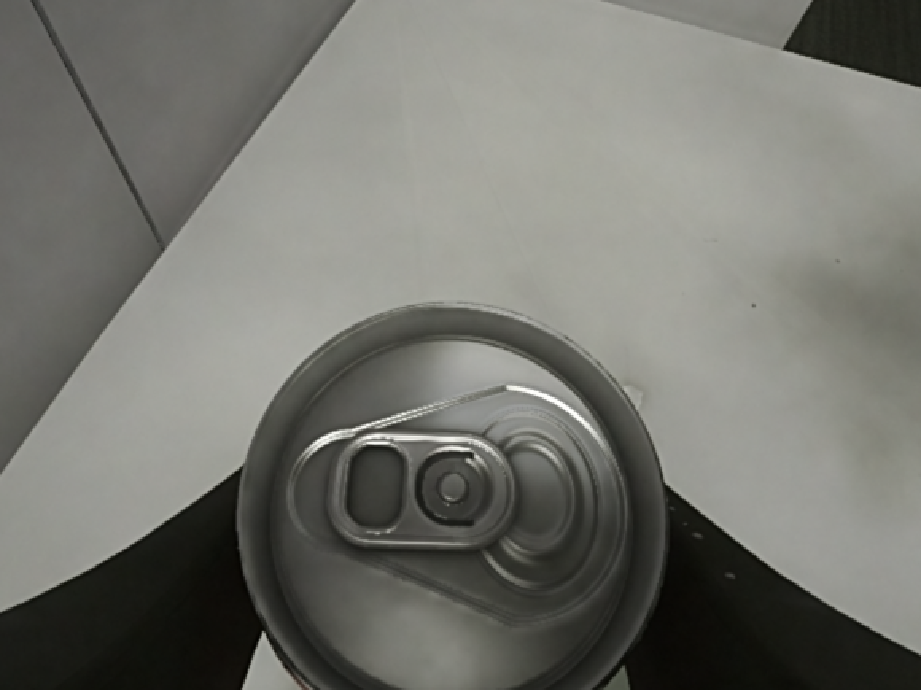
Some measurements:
Could you tell me the width of the red soda can?
Answer: The red soda can is roughly 53 mm across.
Checking: how far is the red soda can from my camera right now?
Answer: In camera coordinates, the red soda can has a depth of 75 mm.
